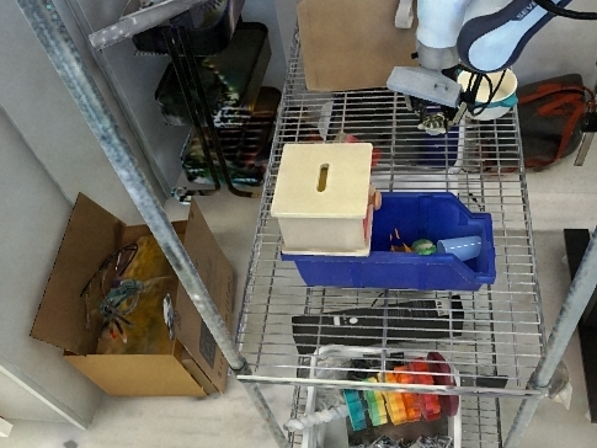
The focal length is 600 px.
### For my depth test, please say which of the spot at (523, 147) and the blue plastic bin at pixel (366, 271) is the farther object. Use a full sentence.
Ranking the spot at (523, 147) and the blue plastic bin at pixel (366, 271) by depth, the farther comes out as the spot at (523, 147).

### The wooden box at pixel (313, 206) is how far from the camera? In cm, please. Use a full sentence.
The wooden box at pixel (313, 206) is at a depth of 91.9 centimetres.

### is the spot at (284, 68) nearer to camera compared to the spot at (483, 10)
No.

